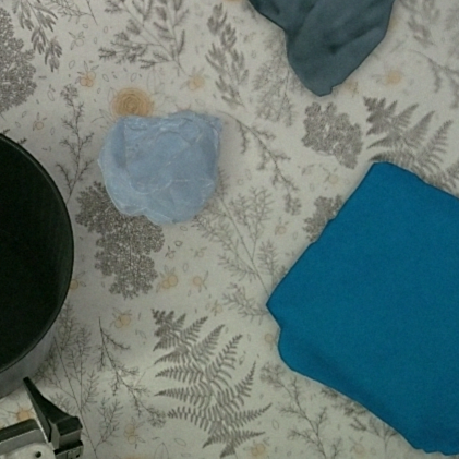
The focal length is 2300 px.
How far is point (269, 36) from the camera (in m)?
2.285
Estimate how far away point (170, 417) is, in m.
2.189
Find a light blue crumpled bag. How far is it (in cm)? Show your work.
Pixel: (139, 158)
Endpoints: (97, 159), (217, 172)
Size in the image = √((217 − 97)² + (172 − 159)²) = 121 px
True size ≈ 12.0 cm
Depth = focal length × true size / size in the image = 2300 × 12.0 / 121 = 228.1 cm
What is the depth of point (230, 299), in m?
2.216
